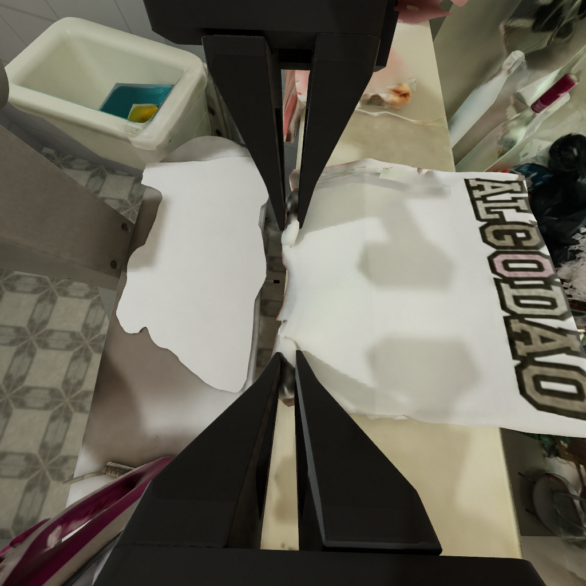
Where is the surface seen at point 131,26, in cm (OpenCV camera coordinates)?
(-61.5, -101.4, 67.2)

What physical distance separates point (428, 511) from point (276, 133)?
233 millimetres

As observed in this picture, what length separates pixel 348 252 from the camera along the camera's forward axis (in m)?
0.120

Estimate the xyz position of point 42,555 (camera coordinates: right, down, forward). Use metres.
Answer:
(-0.294, 0.309, 0.208)

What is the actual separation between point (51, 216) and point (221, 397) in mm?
526

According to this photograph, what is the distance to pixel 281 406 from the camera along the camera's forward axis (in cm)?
12.5

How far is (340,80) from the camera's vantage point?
6.0 cm

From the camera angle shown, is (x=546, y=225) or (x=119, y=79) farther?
(x=119, y=79)

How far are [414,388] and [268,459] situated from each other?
0.083 meters

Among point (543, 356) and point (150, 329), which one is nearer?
point (543, 356)

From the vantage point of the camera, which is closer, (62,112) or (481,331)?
(481,331)

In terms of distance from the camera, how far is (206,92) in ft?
2.559

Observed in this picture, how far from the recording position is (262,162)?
3.21 inches

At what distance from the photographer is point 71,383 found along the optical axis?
3.915 ft

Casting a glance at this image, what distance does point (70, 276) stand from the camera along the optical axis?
538mm

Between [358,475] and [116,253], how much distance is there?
0.724 metres

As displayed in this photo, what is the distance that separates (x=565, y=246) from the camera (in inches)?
23.57
